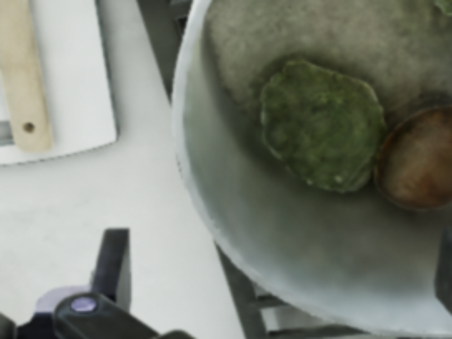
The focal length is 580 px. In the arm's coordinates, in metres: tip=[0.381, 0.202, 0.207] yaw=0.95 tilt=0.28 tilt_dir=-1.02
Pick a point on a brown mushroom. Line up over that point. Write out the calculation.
Brown mushroom: pixel (437, 171)
Spot straight below the gripper: (259, 60)
Offset right in the image ≈ 0.083 m
Offset up in the image ≈ -0.038 m
Image right, in the arm's axes = (cos(yaw), sin(yaw)) = (cos(0.95), sin(0.95)) = (0.582, 0.813)
Image up, in the arm's axes = (-sin(yaw), cos(yaw)) = (-0.813, 0.582)
Move = offset right × image right + offset up × image up = 0.083 × (0.582, 0.813) + (-0.038) × (-0.813, 0.582) = (0.079, 0.045) m
Goal = tip + move = (0.381, 0.202) + (0.079, 0.045) = (0.460, 0.247) m
Length of the move = √(0.079² + 0.045²) = 0.091 m
Lined up already (within 0.02 m)? 0.091 ≥ 0.02, so no
